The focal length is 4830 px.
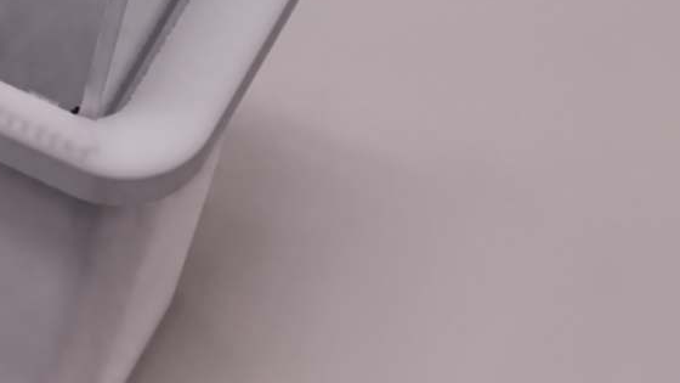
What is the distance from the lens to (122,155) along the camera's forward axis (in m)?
2.217

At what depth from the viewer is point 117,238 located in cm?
229.4

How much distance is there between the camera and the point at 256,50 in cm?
226.8

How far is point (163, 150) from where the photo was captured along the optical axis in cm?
222.3

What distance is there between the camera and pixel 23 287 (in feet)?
7.700
